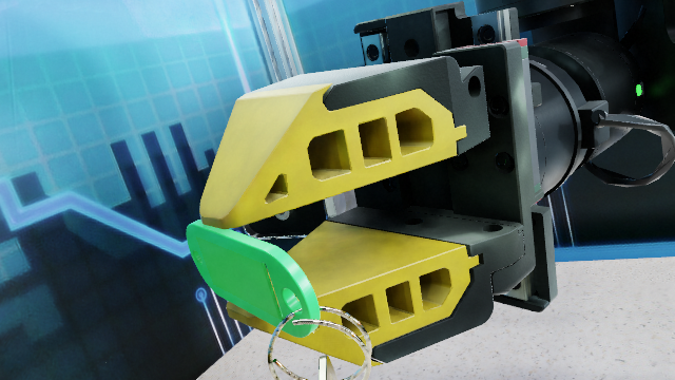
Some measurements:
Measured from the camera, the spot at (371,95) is 123mm away.
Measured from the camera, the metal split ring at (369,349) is 108mm away.
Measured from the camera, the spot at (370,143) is 132mm away.
